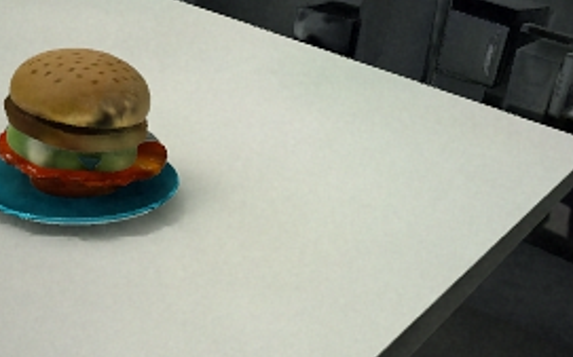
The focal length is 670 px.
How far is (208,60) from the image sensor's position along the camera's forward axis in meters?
0.657

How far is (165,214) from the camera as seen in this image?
1.209 feet

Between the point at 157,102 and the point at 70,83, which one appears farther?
the point at 157,102

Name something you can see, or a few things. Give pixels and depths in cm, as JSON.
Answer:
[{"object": "toy hamburger", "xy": [49, 134], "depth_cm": 34.3}]

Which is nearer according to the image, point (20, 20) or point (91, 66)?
point (91, 66)

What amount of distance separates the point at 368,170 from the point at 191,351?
0.234m

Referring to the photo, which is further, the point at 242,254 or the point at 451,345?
the point at 451,345

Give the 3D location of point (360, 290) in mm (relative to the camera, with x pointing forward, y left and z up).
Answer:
(323, -36, -55)

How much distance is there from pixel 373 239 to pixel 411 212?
0.169 ft

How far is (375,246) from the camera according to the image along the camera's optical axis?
36.6 cm

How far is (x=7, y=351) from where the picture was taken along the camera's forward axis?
0.256 meters

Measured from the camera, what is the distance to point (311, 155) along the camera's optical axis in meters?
0.476

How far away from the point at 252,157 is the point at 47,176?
14.4 centimetres

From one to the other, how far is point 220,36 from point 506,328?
1228mm

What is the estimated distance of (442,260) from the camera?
0.361m

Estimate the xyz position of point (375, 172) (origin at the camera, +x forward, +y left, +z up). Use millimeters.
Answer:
(465, -62, 4)

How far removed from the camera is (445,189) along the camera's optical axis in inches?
17.92

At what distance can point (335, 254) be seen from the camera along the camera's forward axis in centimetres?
35.2
